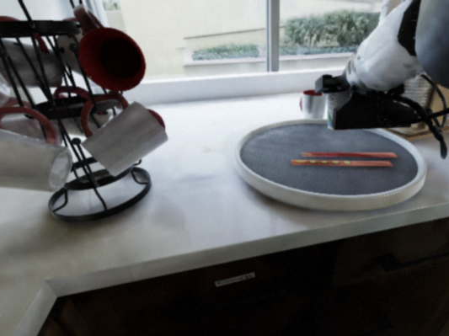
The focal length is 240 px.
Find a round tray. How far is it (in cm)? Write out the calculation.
Location: (268, 174)
Edges: (234, 149), (423, 183)
Size in the image = √((423 - 234)² + (183 - 149)²) = 192 px
Actual size ≈ 42.0 cm
Distance from the camera = focal length · actual size / size in the image = 240 · 42.0 / 192 = 52.5 cm
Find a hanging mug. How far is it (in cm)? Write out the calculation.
Location: (29, 166)
Edges: (29, 107), (29, 190)
Size in the image = 190 - 107 = 83 px
Actual size ≈ 12.0 cm
Distance from the camera = focal length · actual size / size in the image = 240 · 12.0 / 83 = 34.7 cm
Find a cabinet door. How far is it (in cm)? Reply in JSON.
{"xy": [370, 301], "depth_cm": 56.7}
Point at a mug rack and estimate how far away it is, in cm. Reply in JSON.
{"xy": [51, 29], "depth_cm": 34.1}
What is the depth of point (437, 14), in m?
0.032
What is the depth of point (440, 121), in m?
0.712
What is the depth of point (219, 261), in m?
0.387
